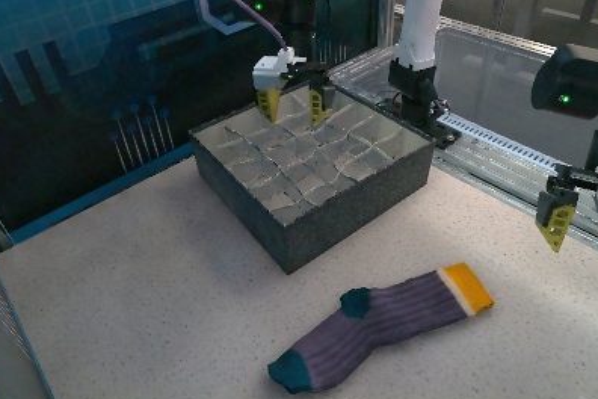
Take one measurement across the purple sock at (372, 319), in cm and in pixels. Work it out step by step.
Actual size ≈ 8.4 cm
Endpoints: (356, 288), (385, 345)
Size in pixels = sqrt((385 - 356)^2 + (345 - 288)^2) = 64 px
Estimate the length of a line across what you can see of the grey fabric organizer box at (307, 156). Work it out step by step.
Actual size ≈ 34.1 cm
Endpoints: (229, 209), (380, 108)
Size in pixels = sqrt((380 - 229)^2 + (209 - 108)^2) = 182 px
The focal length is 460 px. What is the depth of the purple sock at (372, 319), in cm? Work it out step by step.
Depth = focal length * actual size / size in pixels = 460 * 8.4 / 64 = 60.4 cm
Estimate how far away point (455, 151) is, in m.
0.913
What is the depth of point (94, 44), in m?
0.785
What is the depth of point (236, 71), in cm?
101.9
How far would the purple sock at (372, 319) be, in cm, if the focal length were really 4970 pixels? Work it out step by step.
Depth = focal length * actual size / size in pixels = 4970 * 8.4 / 64 = 652.3 cm
